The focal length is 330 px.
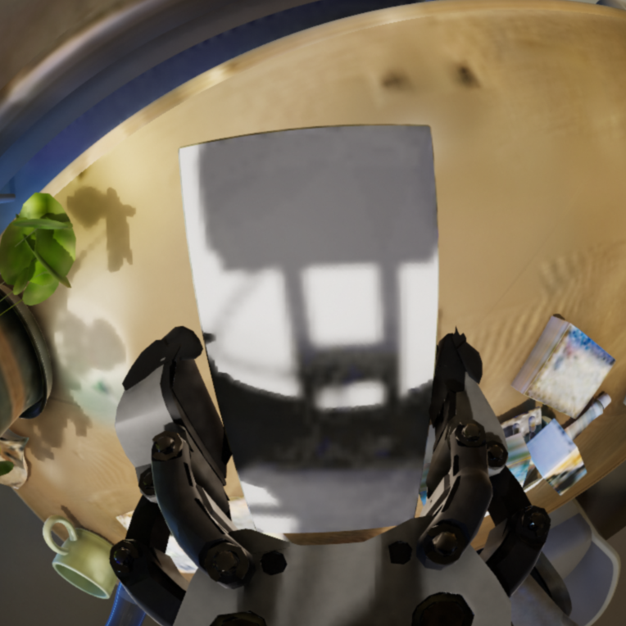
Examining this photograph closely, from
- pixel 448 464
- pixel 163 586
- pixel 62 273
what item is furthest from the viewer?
pixel 62 273

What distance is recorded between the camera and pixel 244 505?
297 mm

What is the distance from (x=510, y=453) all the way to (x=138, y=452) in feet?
0.921

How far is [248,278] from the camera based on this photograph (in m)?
0.095

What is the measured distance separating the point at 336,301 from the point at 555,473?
0.968 ft

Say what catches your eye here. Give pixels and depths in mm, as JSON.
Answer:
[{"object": "light green mug", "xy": [96, 579], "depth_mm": 276}, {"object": "white box", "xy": [341, 342], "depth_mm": 100}, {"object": "white tube", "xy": [597, 408], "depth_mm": 255}]

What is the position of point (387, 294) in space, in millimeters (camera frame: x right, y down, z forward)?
(22, -5, 95)

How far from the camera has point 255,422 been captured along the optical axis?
0.110 meters

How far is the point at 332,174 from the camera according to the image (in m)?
0.085

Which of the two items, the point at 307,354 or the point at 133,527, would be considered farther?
the point at 307,354

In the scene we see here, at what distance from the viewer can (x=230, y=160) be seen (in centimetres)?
8.4

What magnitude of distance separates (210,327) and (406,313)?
61 mm

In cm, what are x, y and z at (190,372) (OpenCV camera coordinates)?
(-3.8, 1.8, 9.5)

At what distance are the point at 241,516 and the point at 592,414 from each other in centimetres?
41.1

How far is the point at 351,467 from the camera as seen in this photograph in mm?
116

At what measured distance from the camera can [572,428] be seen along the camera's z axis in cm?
26.6

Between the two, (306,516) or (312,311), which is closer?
(312,311)

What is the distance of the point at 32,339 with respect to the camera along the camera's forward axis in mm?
216
